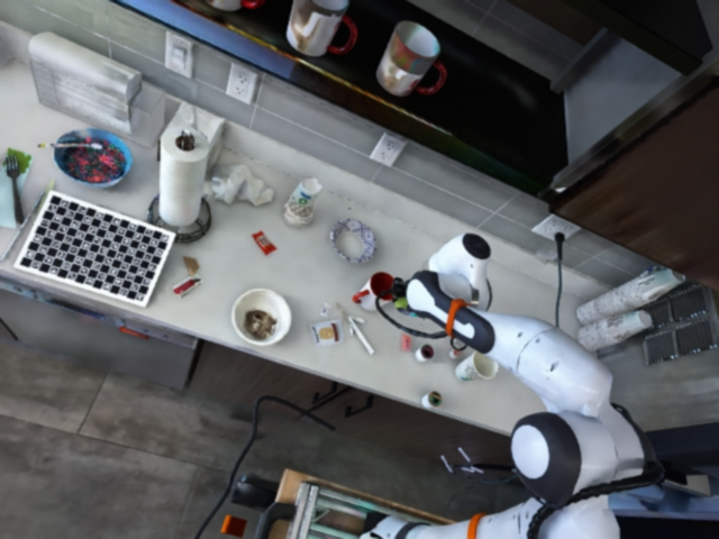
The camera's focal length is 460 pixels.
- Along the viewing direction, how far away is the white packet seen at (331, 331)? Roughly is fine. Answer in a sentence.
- The distance between the camera and the white packet seen at (331, 331) comes out to 4 ft.
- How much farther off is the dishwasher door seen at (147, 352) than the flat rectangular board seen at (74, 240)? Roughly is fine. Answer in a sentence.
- Depth-wise, the dishwasher door seen at (147, 352) exceeds the flat rectangular board seen at (74, 240) by 1 ft.
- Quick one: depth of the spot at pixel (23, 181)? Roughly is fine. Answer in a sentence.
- In camera coordinates, the spot at pixel (23, 181) has a depth of 4 ft.
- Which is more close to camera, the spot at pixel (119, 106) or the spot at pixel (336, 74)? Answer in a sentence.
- The spot at pixel (119, 106) and the spot at pixel (336, 74) differ in depth, and the closer of them is the spot at pixel (336, 74).
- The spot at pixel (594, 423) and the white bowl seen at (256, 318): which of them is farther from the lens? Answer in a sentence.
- Of the pair the spot at pixel (594, 423) and the white bowl seen at (256, 318), the one farther out is the white bowl seen at (256, 318).
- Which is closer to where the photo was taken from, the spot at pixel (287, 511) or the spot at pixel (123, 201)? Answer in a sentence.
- Looking at the spot at pixel (287, 511) and the spot at pixel (123, 201), what sits nearer the lens is the spot at pixel (287, 511).
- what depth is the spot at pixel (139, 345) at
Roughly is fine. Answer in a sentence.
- The distance between the camera and the spot at pixel (139, 345) comes out to 4 ft.
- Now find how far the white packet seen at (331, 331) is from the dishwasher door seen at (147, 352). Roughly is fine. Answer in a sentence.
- The direct distance between the dishwasher door seen at (147, 352) and the white packet seen at (331, 331) works out to 2 ft.
